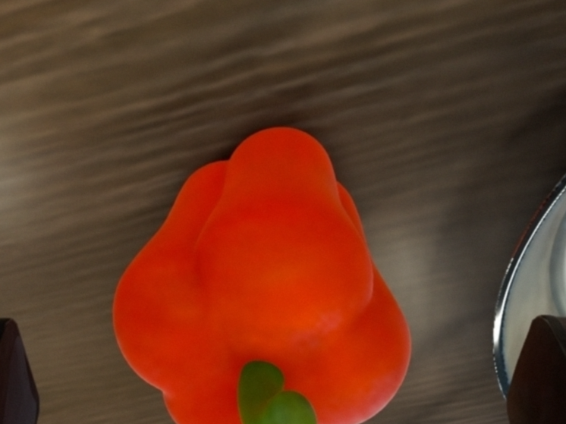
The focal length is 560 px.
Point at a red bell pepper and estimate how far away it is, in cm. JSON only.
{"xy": [239, 327], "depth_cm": 8.2}
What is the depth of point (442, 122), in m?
0.131
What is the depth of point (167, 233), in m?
0.097
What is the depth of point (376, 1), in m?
0.119
